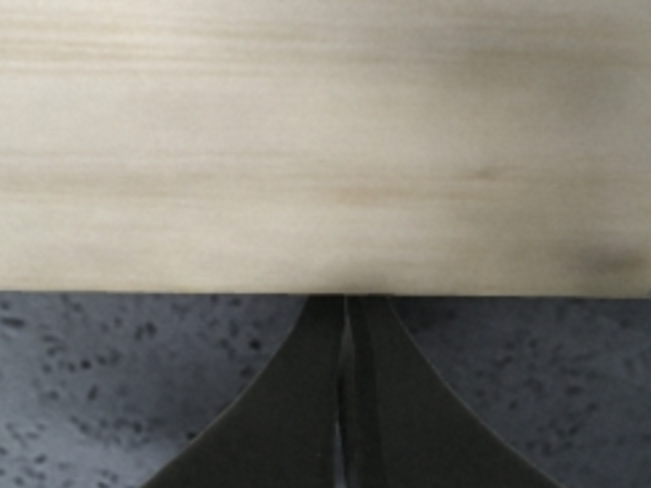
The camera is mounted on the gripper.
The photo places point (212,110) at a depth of 0.097m.
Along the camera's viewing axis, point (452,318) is 0.131m out.
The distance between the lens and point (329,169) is 0.100m.
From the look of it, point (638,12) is 0.096m from the camera.
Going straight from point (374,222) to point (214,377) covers 0.051m.
